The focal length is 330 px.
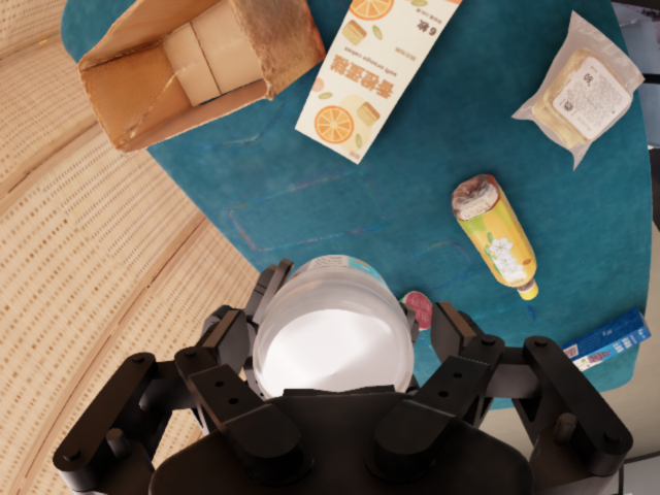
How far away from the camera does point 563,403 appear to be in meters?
0.064

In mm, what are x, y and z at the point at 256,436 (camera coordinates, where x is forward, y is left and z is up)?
(56, 14, -37)

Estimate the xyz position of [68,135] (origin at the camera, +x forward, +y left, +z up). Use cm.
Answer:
(73.1, 78.2, 33.5)

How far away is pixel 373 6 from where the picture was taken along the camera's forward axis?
244 mm

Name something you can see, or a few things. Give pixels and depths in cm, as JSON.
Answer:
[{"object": "brown cardboard box", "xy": [235, 50], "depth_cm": 35.2}, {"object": "packaged food", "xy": [583, 91], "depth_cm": 22.2}, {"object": "blue cookie box", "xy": [618, 334], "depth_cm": 41.9}, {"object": "tea bottle", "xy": [504, 260], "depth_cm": 37.6}]

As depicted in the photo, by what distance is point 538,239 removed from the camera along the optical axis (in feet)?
1.331

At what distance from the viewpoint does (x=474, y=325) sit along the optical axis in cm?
12.2

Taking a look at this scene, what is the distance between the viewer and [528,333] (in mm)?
542

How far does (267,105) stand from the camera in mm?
403

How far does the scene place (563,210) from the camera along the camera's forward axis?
1.188 feet

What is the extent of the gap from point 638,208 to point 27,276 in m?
1.287

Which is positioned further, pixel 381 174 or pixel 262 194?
pixel 262 194

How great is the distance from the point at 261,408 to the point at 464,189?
0.376m

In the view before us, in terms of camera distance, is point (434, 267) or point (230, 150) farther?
point (434, 267)

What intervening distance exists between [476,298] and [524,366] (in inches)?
18.70

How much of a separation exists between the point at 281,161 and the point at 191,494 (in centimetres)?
44.8

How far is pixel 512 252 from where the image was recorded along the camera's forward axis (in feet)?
1.194
